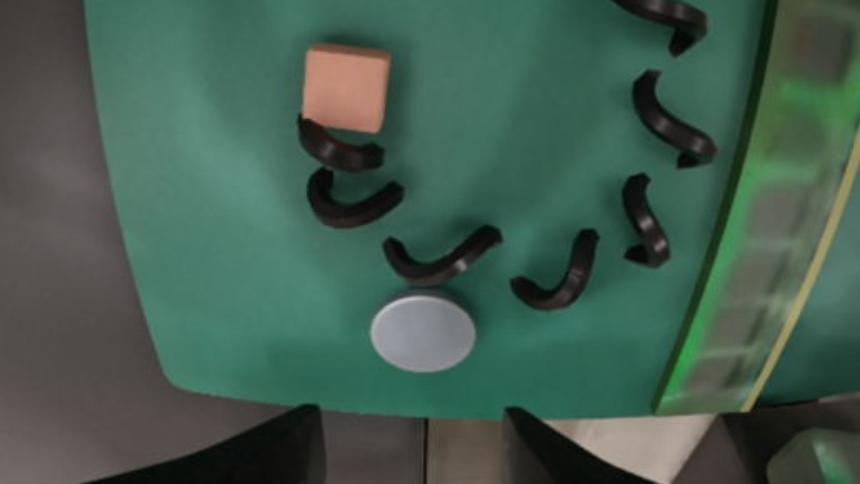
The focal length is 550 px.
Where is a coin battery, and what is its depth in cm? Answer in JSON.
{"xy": [447, 339], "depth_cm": 10.1}
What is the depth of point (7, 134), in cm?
9.6
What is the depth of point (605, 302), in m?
0.102
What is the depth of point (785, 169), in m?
0.084
